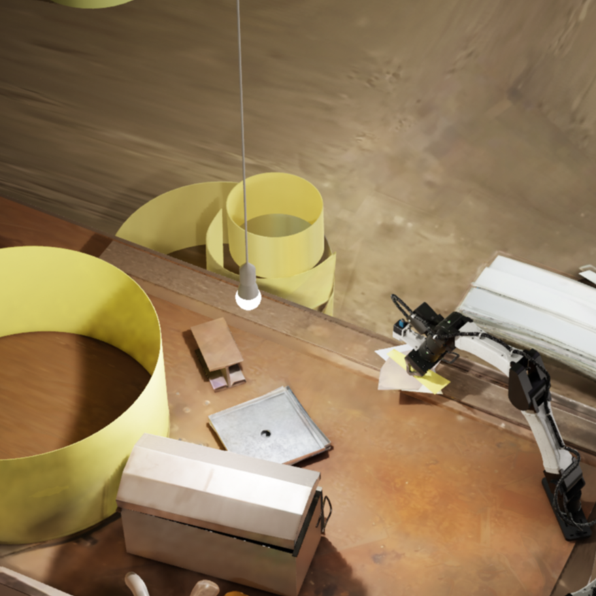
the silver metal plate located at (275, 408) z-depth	448 cm
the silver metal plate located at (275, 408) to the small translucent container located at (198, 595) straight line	63 cm
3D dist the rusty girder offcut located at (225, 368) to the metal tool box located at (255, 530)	67 cm
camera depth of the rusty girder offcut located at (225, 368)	450 cm
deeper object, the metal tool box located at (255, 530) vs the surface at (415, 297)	the surface at (415, 297)
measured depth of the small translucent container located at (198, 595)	405 cm
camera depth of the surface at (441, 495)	431 cm
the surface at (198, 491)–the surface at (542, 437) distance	86 cm
